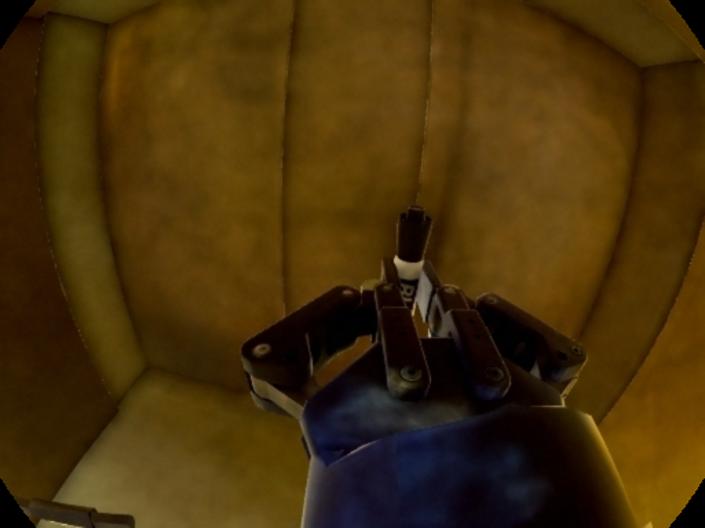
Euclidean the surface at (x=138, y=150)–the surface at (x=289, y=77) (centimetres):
12.9
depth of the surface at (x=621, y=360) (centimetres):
14.5
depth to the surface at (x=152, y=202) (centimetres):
17.8
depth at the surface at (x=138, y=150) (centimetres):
16.2
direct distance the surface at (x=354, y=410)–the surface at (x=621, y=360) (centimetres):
23.2
